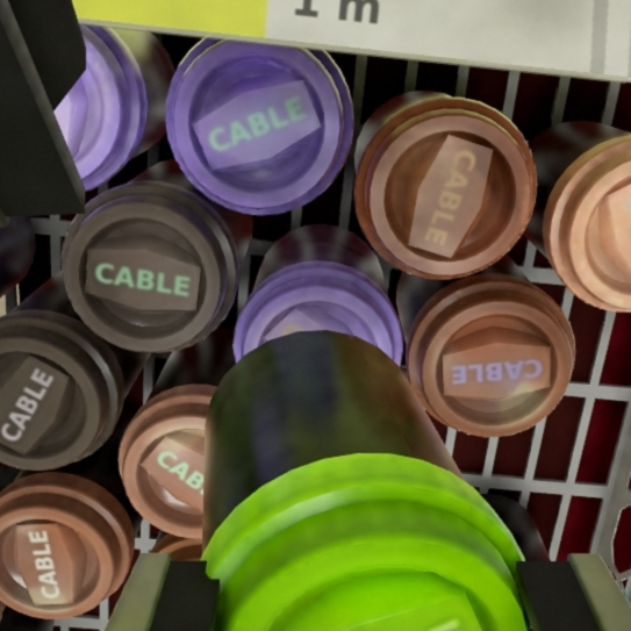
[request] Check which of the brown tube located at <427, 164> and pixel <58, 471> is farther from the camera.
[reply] My answer is pixel <58, 471>.
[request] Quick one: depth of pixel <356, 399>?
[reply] I'd say 13.2 cm.
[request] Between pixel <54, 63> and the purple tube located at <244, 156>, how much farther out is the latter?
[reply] 12.9 cm farther.
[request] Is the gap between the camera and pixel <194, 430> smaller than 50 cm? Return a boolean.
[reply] true
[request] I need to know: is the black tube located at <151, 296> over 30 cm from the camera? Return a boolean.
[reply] false
